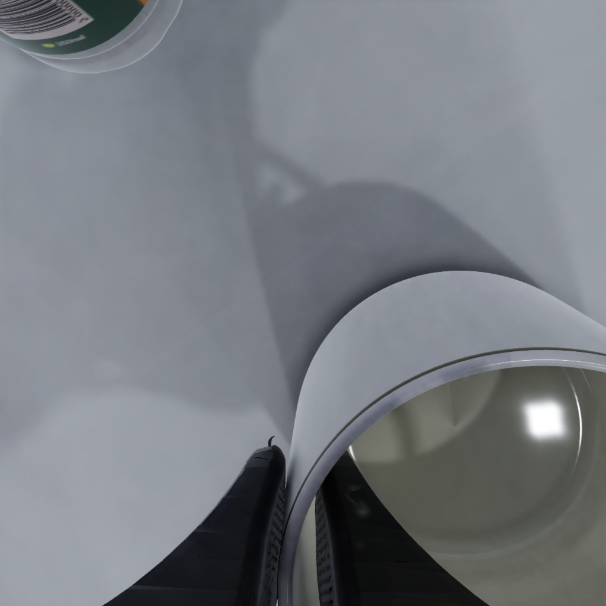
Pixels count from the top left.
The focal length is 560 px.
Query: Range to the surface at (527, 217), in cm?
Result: around 17 cm
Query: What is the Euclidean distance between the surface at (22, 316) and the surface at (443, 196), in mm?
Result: around 140 mm
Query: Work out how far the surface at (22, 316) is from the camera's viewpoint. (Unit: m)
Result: around 0.19 m
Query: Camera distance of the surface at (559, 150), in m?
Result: around 0.17 m
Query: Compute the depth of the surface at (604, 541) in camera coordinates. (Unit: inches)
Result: around 6 in
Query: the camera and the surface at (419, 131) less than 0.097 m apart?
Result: no
